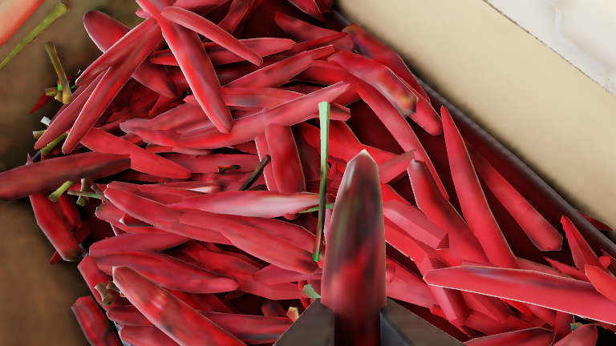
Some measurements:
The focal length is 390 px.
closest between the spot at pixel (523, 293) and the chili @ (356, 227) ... chili @ (356, 227)
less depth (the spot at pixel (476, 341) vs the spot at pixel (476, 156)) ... spot at pixel (476, 341)
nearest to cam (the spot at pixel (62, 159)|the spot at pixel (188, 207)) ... spot at pixel (188, 207)
